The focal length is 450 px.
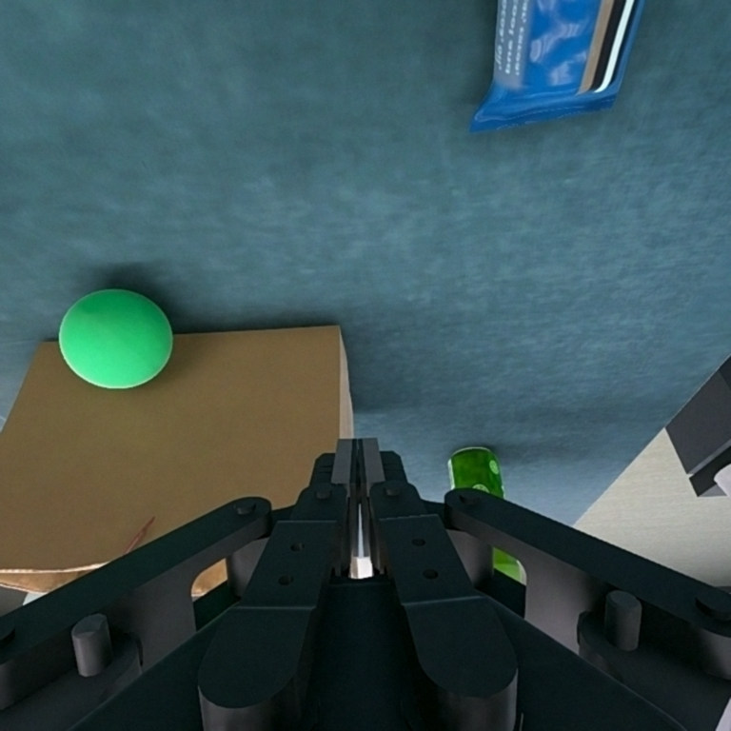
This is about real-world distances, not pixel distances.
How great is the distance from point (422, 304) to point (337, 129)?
132mm

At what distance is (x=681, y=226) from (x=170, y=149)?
28.7 cm

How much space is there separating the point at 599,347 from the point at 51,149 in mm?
379

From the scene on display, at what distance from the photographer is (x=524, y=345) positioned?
35.4 centimetres

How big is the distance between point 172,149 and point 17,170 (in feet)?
0.272

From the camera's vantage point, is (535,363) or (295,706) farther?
(535,363)

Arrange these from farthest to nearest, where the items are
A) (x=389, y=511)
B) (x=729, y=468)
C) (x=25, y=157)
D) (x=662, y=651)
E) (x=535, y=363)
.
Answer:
(x=729, y=468) → (x=535, y=363) → (x=25, y=157) → (x=389, y=511) → (x=662, y=651)

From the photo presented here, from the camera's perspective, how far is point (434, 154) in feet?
0.739

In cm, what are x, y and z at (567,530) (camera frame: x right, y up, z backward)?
(4.2, -3.4, -9.2)

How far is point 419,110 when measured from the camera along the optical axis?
20.8 cm

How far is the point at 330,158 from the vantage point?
0.741 feet

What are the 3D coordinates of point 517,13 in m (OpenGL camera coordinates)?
(0.052, 0.120, -0.153)

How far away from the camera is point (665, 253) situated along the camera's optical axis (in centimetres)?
28.0

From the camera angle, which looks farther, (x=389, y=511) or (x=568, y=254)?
(x=568, y=254)

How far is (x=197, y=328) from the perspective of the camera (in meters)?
0.329

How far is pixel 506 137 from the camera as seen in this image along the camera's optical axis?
0.718ft

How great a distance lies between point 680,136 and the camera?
22.0cm
